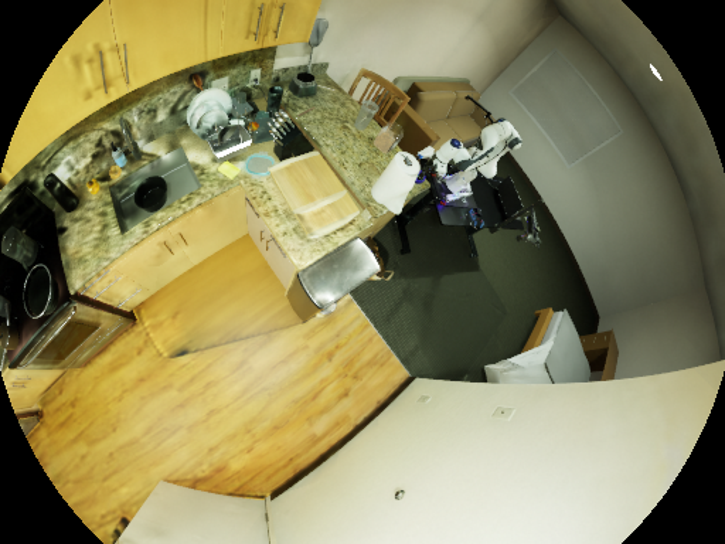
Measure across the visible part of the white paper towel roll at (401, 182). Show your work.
Actual size ≈ 15.7 cm
Edges: (383, 171), (411, 189)
Apparent size = √((411 - 383)² + (189 - 171)²) = 33 px
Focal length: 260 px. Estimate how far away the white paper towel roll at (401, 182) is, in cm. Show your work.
Depth = focal length × actual size / apparent size = 260 × 15.7 / 33 = 123.7 cm
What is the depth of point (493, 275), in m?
2.891
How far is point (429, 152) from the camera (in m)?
1.305
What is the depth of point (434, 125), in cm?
263.1
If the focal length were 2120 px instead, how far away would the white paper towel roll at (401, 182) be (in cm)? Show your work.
Depth = focal length × actual size / apparent size = 2120 × 15.7 / 33 = 1008.6 cm
